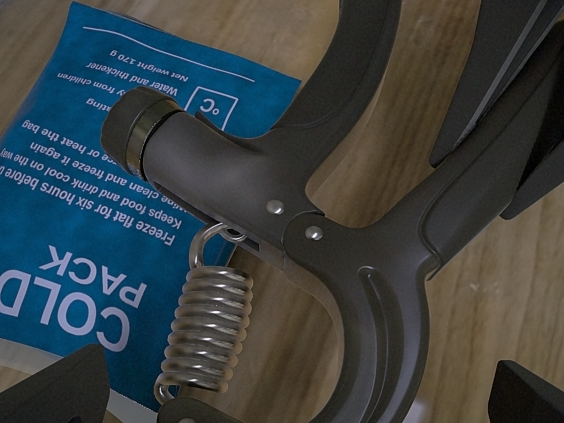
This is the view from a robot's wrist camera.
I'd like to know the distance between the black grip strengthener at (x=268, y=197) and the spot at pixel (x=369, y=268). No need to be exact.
3 cm
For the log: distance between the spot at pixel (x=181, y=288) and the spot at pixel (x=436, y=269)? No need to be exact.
11 cm
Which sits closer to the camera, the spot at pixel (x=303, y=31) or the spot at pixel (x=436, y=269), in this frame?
the spot at pixel (x=436, y=269)
